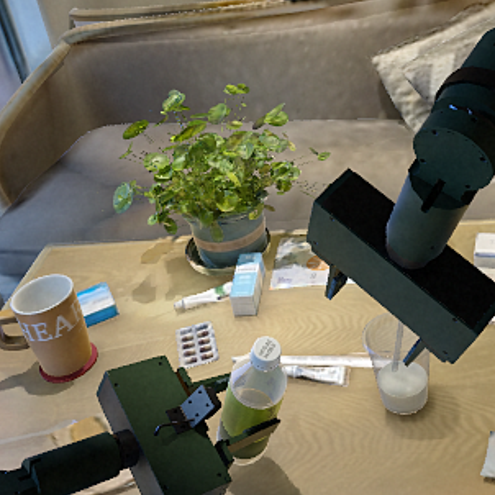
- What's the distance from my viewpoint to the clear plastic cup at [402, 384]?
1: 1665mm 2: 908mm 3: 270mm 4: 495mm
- 2
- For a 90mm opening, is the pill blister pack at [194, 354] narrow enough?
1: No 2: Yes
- 2
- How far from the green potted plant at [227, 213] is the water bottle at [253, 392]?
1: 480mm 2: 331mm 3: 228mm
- 1
